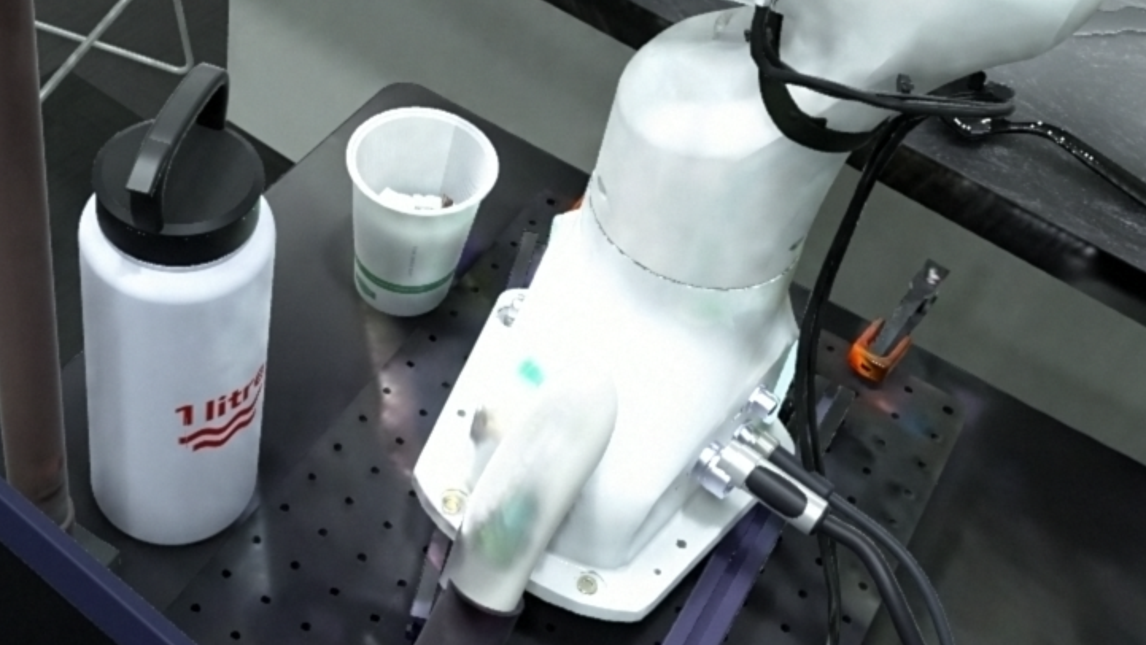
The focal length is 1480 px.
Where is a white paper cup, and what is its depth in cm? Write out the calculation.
Location: (390, 239)
Opposite edges: (422, 108), (422, 312)
Apparent size = 312 - 108 = 204 px
Physical size ≈ 12.9 cm
Distance from the camera = focal length * physical size / apparent size = 1480 * 12.9 / 204 = 93.6 cm
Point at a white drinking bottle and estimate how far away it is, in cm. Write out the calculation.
Location: (193, 315)
Opposite edges: (83, 304), (270, 304)
Apparent size = 270 - 83 = 187 px
Physical size ≈ 8.7 cm
Distance from the camera = focal length * physical size / apparent size = 1480 * 8.7 / 187 = 68.9 cm
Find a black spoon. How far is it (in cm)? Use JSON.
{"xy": [979, 127], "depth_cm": 99.8}
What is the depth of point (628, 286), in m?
0.73
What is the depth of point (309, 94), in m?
2.22
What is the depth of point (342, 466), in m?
0.83
